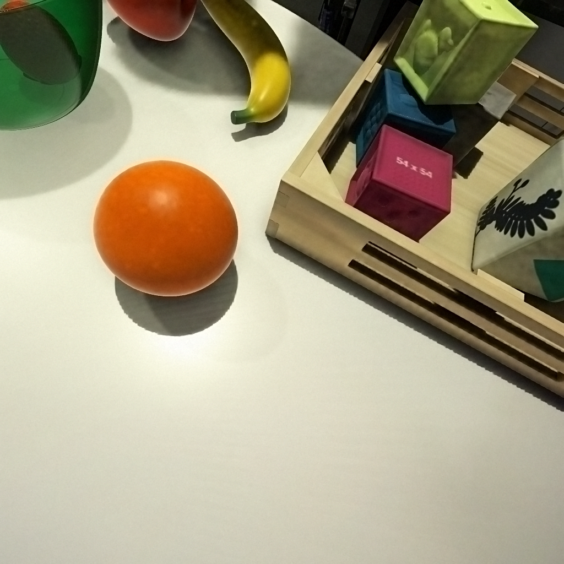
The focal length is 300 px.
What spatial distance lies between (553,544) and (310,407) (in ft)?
0.52

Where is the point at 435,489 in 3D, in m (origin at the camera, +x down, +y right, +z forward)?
(0.117, 0.087, 0.172)

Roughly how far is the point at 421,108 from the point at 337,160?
7.0cm

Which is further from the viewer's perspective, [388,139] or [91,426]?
[388,139]

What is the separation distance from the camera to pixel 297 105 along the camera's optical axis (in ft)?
0.94

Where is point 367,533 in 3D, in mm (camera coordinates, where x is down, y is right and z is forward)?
(129, 43, 156)

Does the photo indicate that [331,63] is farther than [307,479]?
Yes

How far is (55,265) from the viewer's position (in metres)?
0.18

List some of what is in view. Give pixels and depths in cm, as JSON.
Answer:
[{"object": "yellow banana", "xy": [266, 108], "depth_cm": 24.3}, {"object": "light green cube", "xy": [452, 52], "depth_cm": 19.9}, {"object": "toy orange", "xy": [153, 228], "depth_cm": 12.9}]

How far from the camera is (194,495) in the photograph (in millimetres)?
147

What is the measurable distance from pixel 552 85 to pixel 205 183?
0.38 metres

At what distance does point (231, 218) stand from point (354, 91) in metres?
0.15

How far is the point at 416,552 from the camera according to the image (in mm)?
157

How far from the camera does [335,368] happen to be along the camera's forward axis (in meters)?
0.19

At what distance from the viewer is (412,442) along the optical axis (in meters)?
0.18

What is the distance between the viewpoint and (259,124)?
26.4 cm

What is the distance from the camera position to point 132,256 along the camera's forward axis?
132 millimetres

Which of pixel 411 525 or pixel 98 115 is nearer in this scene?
pixel 411 525
